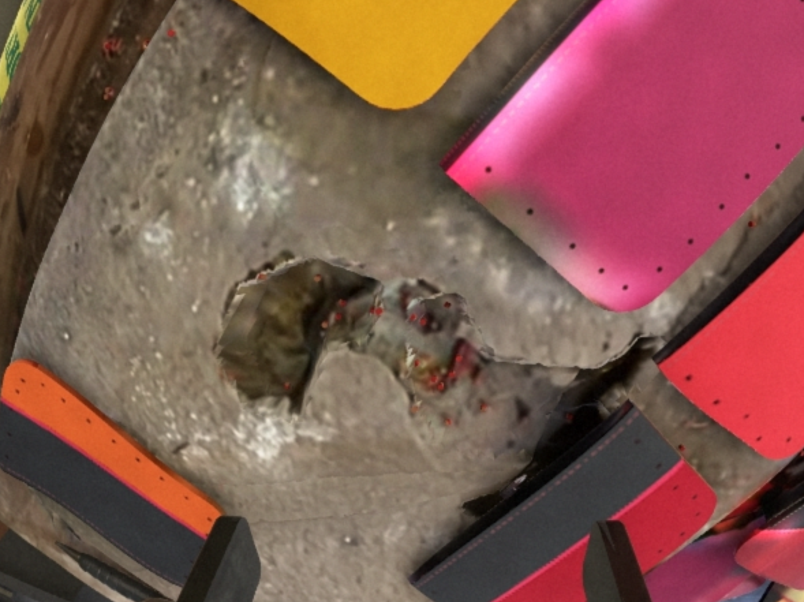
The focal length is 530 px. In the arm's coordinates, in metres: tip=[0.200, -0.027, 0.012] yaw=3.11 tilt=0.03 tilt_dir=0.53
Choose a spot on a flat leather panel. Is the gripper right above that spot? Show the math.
Flat leather panel: at (109, 470)
Where the gripper would land: (429, 422)
Error right in the image ~ -0.129 m
Error up in the image ~ -0.031 m
Image right, in the arm's axes = (cos(yaw), sin(yaw)) = (cos(3.11), sin(3.11)) = (-1.000, 0.032)
Image up, in the arm's axes = (-sin(yaw), cos(yaw)) = (-0.032, -1.000)
Move = error right * image right + error up * image up = -0.129 * (-1.000, 0.032) + (-0.031) * (-0.032, -1.000) = (0.130, 0.027) m
Target = tip + move = (0.200, -0.027) + (0.130, 0.027) = (0.330, 0.000) m
Distance to move = sqrt(0.130**2 + 0.027**2) = 0.133 m
Lined up (within 0.02 m)? 0.133 >= 0.02, so no
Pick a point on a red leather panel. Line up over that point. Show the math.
Red leather panel: at (785, 310)
Where the gripper would land: (429, 422)
Error right in the image ~ 0.107 m
Error up in the image ~ 0.044 m
Image right, in the arm's axes = (cos(yaw), sin(yaw)) = (cos(3.11), sin(3.11)) = (-1.000, 0.032)
Image up, in the arm's axes = (-sin(yaw), cos(yaw)) = (-0.032, -1.000)
Move = error right * image right + error up * image up = 0.107 * (-1.000, 0.032) + 0.044 * (-0.032, -1.000) = (-0.108, -0.041) m
Target = tip + move = (0.200, -0.027) + (-0.108, -0.041) = (0.092, -0.068) m
Distance to move = sqrt((-0.108)**2 + (-0.041)**2) = 0.116 m
Lined up before moving (within 0.02 m)? 0.116 >= 0.02, so no
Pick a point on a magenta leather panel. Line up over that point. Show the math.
Magenta leather panel: at (684, 22)
Where the gripper would land: (429, 422)
Error right in the image ~ 0.065 m
Error up in the image ~ 0.121 m
Image right, in the arm's axes = (cos(yaw), sin(yaw)) = (cos(3.11), sin(3.11)) = (-1.000, 0.032)
Image up, in the arm's axes = (-sin(yaw), cos(yaw)) = (-0.032, -1.000)
Move = error right * image right + error up * image up = 0.065 * (-1.000, 0.032) + 0.121 * (-0.032, -1.000) = (-0.069, -0.119) m
Target = tip + move = (0.200, -0.027) + (-0.069, -0.119) = (0.131, -0.146) m
Distance to move = sqrt((-0.069)**2 + (-0.119)**2) = 0.138 m
Lined up before moving (within 0.02 m)? 0.138 >= 0.02, so no
